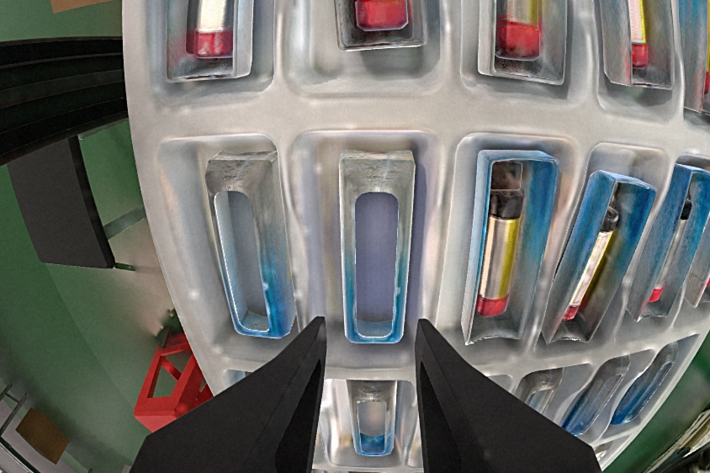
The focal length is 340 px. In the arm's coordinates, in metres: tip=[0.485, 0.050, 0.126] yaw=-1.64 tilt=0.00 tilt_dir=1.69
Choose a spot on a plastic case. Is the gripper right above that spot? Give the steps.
Plastic case: at (352, 169)
Where the gripper would land: (372, 275)
Offset right in the picture: about -0.008 m
Offset up in the picture: about 0.053 m
Picture right, in the arm's axes = (cos(yaw), sin(yaw)) = (cos(-1.64), sin(-1.64)) = (-0.069, -0.998)
Picture up, in the arm's axes = (-sin(yaw), cos(yaw)) = (0.998, -0.069)
Move = offset right * picture right + offset up * picture up = -0.008 * (-0.069, -0.998) + 0.053 * (0.998, -0.069) = (0.053, 0.004) m
Goal = tip + move = (0.485, 0.050) + (0.053, 0.004) = (0.538, 0.054) m
Length of the move = sqrt(0.053^2 + 0.004^2) = 0.053 m
Lined up (within 0.02 m)? 0.053 >= 0.02, so no
